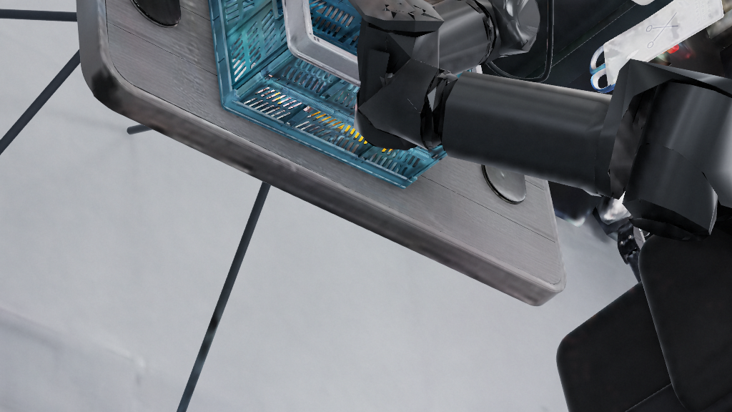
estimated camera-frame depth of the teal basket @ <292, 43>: 2.7 m.
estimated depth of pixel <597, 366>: 2.4 m.
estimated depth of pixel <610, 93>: 4.6 m.
